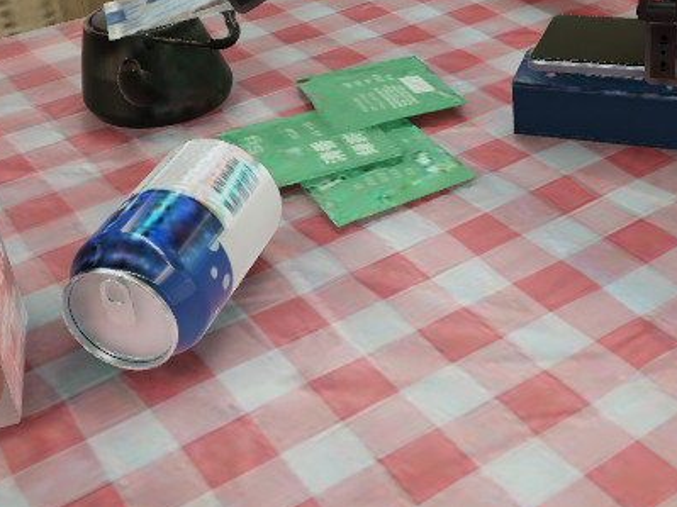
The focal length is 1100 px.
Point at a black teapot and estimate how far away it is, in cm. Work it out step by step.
Pixel: (172, 92)
Endpoints: (81, 67), (230, 69)
Apparent size = sqrt((230 - 81)**2 + (69 - 67)**2) = 149 px
Actual size ~ 9.3 cm
Distance from the camera = focal length * actual size / apparent size = 1100 * 9.3 / 149 = 68.7 cm
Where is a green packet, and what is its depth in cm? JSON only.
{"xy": [275, 141], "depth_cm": 67.4}
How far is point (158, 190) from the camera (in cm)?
50.9
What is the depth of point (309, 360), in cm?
50.7
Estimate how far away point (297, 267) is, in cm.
57.2
